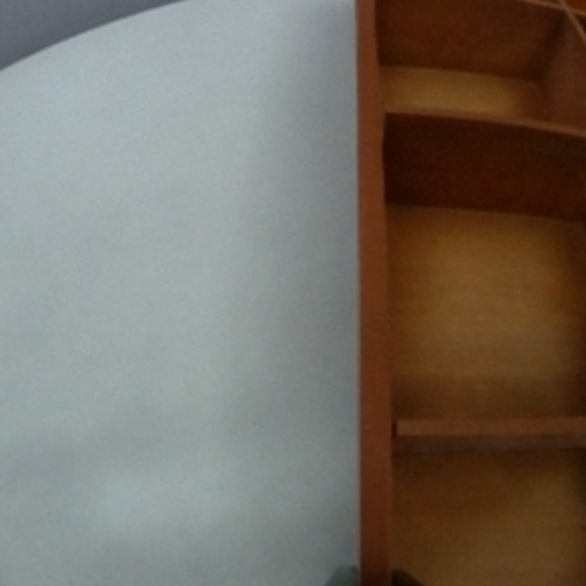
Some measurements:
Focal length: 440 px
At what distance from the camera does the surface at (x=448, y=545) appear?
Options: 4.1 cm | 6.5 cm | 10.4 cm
10.4 cm
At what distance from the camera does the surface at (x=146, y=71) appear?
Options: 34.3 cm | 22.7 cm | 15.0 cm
22.7 cm
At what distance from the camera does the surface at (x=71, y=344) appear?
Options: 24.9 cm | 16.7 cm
16.7 cm
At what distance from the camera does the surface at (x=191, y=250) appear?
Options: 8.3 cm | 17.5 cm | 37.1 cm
17.5 cm
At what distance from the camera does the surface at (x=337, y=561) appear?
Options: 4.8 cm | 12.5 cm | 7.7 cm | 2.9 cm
12.5 cm
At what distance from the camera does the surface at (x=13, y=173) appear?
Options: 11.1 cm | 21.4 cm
21.4 cm
